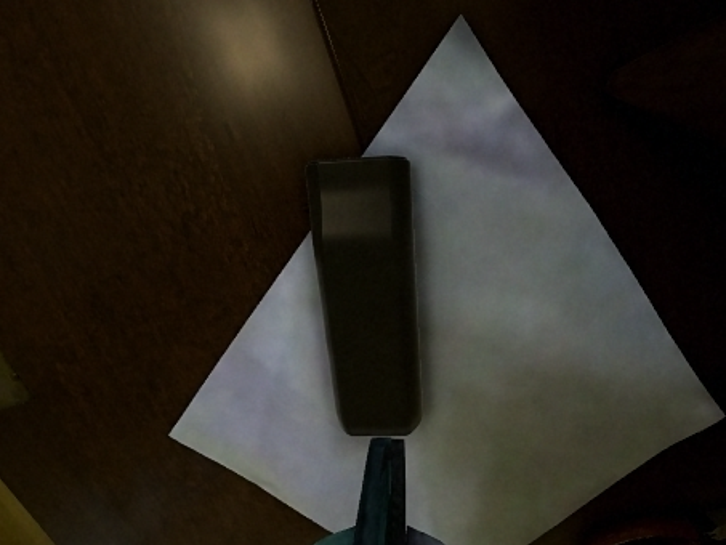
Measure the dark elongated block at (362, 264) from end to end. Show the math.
Real span ≈ 15.3 cm
Edge pixels: (357, 157), (372, 435)
Apparent span = √((372 − 357)² + (435 − 157)²) = 278 px
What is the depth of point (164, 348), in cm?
18.1
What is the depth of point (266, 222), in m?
0.16
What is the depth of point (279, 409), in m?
0.19
